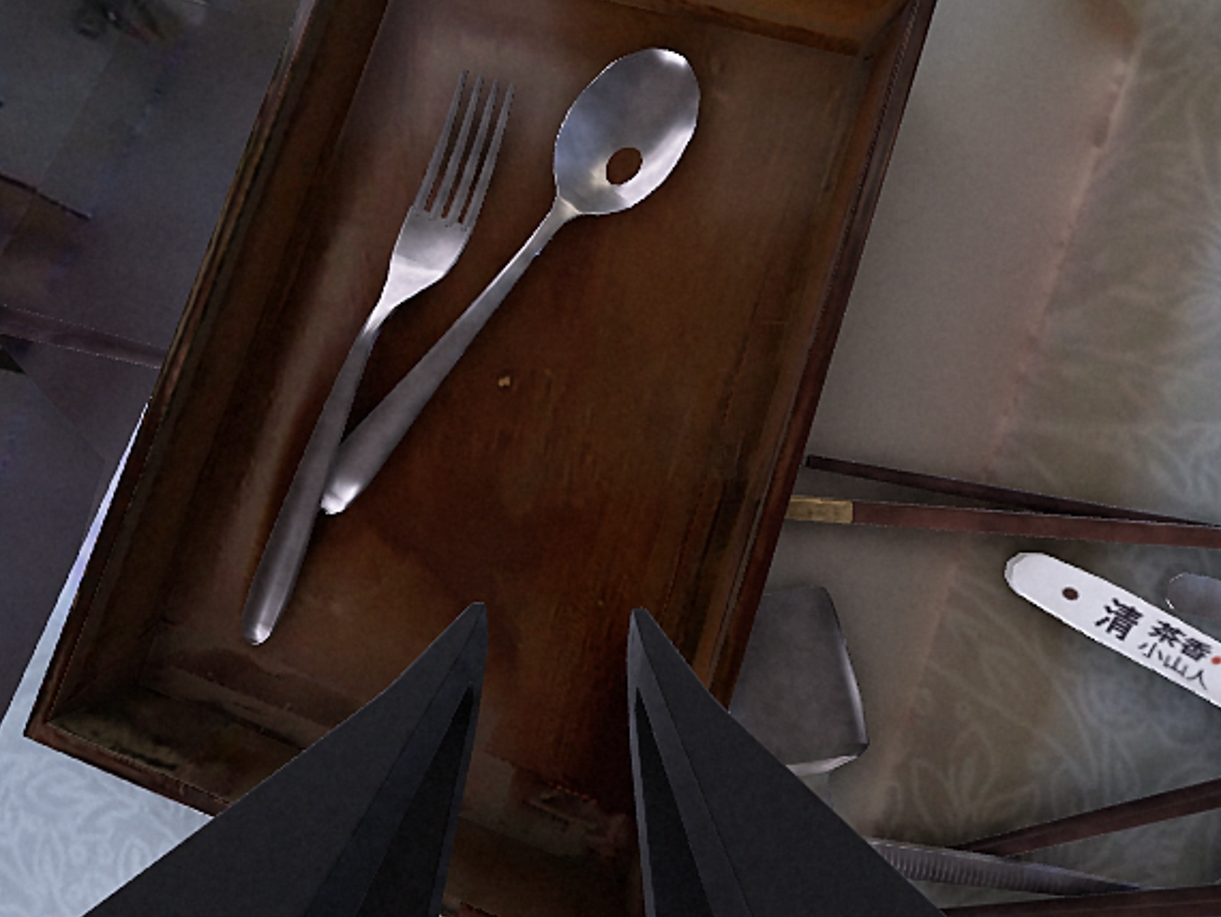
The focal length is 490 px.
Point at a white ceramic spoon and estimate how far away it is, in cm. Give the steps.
Position in the image: (1074, 603)
Opposite edges: (1136, 661), (1166, 613)
Apparent size = √((1166 − 1136)² + (661 − 613)²) = 57 px
Real size ≈ 1.6 cm
Depth = focal length × real size ÷ apparent size = 490 × 1.6 ÷ 57 = 13.8 cm
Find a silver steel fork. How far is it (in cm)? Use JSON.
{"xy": [425, 245], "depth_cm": 16.8}
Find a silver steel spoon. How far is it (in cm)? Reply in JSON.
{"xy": [650, 110], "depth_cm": 16.3}
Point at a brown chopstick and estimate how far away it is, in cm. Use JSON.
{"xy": [1114, 819], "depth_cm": 13.5}
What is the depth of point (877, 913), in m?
0.041
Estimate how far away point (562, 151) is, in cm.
15.9
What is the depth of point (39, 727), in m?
0.137
